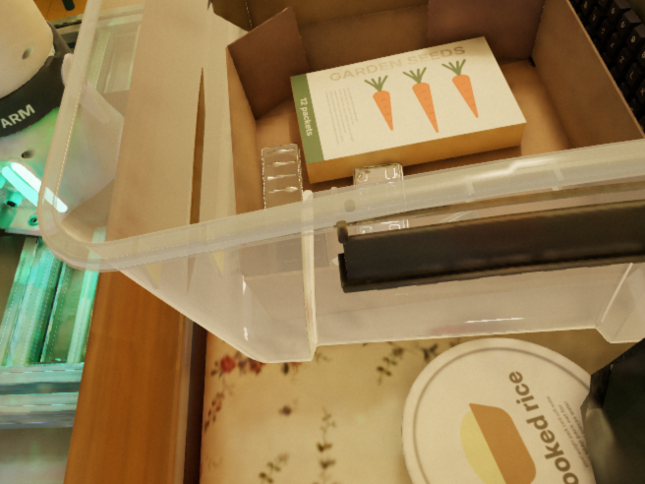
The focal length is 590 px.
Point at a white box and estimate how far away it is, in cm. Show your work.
Position in the image: (470, 119)
Edges: (298, 128), (510, 89)
Size in pixels = sqrt((510 - 298)^2 + (128 - 89)^2) = 216 px
Real size: about 18.8 cm
Distance from the camera = focal length * real size / size in pixels = 590 * 18.8 / 216 = 51.4 cm
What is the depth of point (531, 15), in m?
0.536
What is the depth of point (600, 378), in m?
0.337
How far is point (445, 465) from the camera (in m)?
0.362
